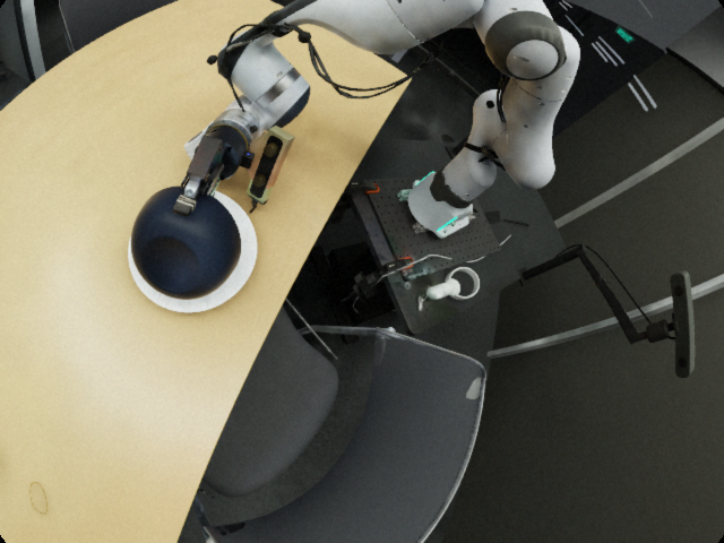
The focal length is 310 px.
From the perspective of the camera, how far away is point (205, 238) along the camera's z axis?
0.34 m

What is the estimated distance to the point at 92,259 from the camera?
375 millimetres

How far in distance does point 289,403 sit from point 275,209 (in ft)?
1.43

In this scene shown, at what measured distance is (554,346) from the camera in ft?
5.29

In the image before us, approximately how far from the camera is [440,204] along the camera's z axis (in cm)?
75.6

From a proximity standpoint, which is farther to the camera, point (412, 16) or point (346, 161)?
point (346, 161)

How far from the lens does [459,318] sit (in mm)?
2065

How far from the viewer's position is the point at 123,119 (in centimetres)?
46.8

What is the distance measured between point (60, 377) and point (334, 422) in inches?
52.40

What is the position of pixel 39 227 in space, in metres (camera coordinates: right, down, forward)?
(-0.578, -0.078, 0.330)

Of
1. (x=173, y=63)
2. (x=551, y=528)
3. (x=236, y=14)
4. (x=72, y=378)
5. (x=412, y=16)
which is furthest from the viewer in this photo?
(x=551, y=528)

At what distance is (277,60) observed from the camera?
1.325 feet

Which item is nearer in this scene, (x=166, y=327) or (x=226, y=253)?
(x=226, y=253)

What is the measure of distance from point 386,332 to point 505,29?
520 mm

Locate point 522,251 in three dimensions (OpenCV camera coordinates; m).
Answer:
(0.623, -0.077, 1.090)

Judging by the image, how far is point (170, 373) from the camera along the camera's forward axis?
38.8cm

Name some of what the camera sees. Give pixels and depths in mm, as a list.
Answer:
- controller (438,292): 776 mm
- black bowl (208,253): 352 mm

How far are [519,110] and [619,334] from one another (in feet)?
4.90
